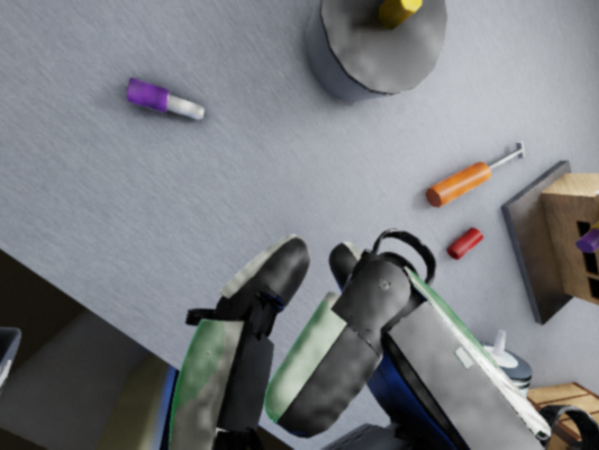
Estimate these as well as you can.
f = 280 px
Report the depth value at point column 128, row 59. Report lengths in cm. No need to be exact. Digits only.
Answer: 20
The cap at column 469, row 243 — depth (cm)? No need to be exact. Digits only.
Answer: 29
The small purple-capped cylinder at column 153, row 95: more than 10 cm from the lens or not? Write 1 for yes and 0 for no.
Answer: 1
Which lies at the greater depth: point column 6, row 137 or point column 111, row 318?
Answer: point column 111, row 318
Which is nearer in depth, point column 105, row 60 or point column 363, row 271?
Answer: point column 363, row 271
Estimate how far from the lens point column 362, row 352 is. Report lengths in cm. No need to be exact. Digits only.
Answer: 7
